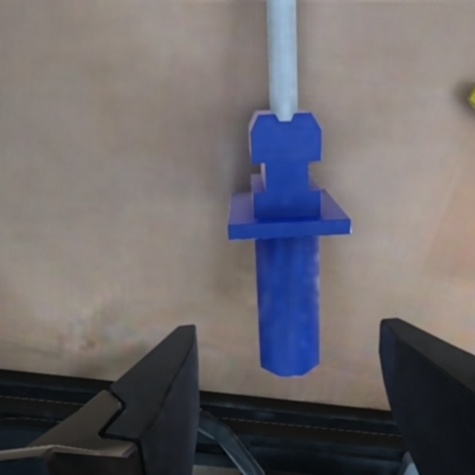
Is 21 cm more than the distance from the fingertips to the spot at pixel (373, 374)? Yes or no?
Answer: Yes.
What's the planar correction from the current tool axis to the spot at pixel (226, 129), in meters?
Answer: It's 0.015 m to the left and 0.047 m up in the gripper's frame.
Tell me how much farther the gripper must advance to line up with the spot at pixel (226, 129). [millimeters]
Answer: The spot at pixel (226, 129): 44 mm.
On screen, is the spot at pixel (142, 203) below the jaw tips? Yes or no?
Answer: No.
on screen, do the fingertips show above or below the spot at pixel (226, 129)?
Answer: In the picture, the fingertips are below the spot at pixel (226, 129).
